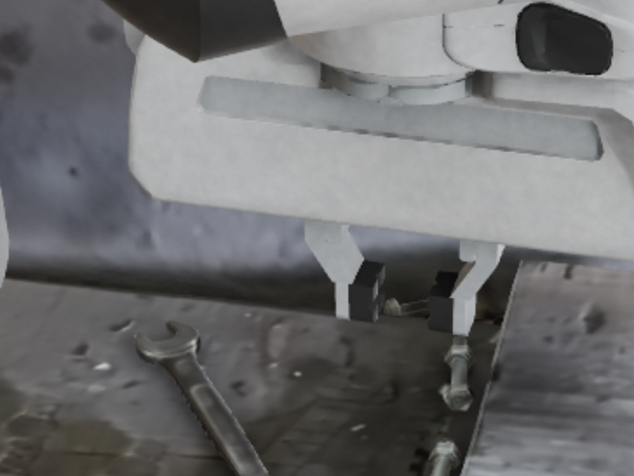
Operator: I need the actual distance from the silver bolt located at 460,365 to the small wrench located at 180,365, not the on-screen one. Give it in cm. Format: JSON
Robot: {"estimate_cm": 11.7}
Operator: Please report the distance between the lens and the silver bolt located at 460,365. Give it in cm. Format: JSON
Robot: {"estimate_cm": 85.6}
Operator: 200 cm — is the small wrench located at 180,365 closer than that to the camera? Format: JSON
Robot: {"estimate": true}
